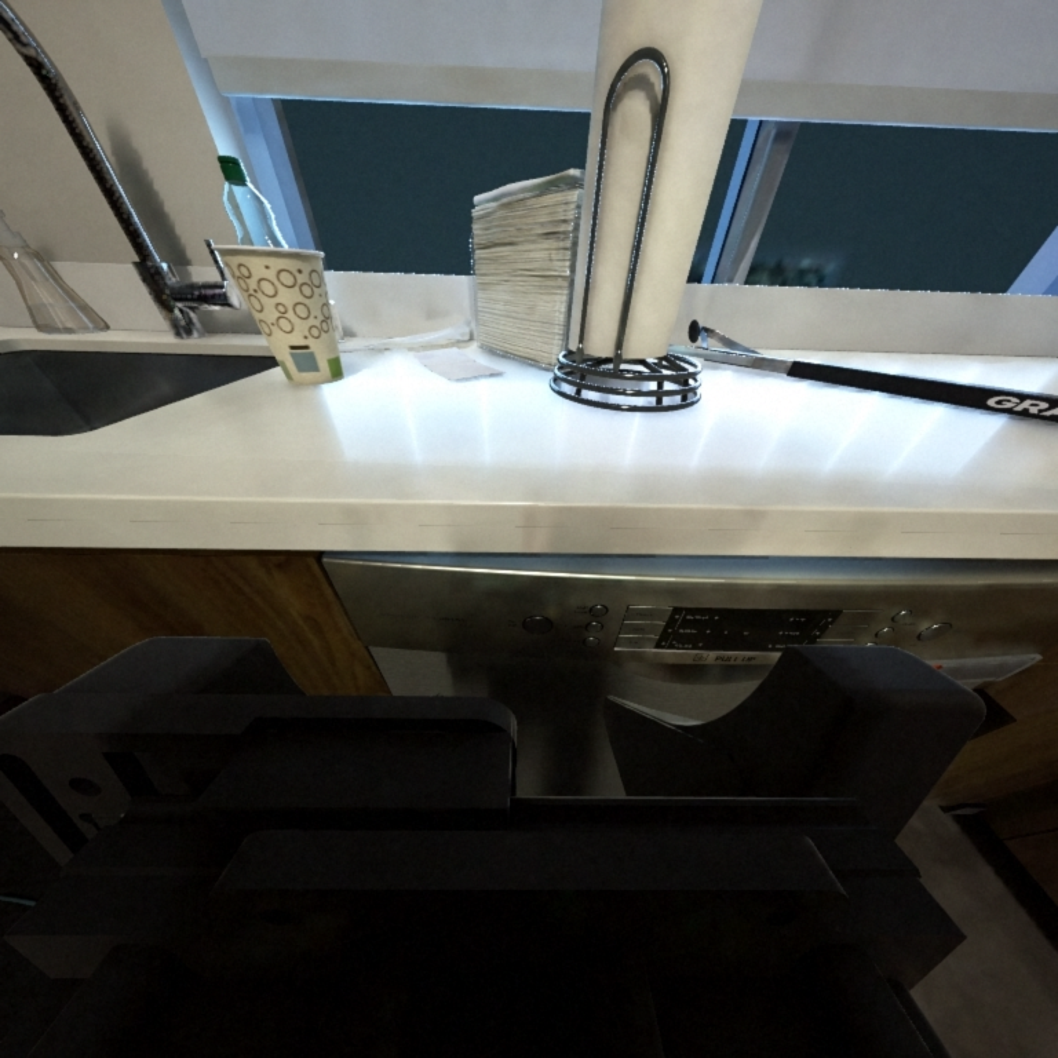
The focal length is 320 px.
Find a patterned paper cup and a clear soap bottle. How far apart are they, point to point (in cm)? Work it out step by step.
Patterned paper cup: pixel (296, 334), depth ≈ 31.7 cm
Clear soap bottle: pixel (37, 285), depth ≈ 53.4 cm
Offset in the image plane ≈ 63.6 cm
Depth offset = 53.4 - 31.7 = 21.7 cm
Straight-line distance = √(offset in the image plane² + depth offset²) = √(63.6² + 21.7²) = 67.2 cm
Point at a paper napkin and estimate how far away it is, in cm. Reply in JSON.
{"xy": [449, 358], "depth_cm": 47.5}
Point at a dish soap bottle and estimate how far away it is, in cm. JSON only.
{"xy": [244, 197], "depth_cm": 47.4}
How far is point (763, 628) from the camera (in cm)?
22.7
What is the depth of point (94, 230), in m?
0.55
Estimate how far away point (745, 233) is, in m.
0.62
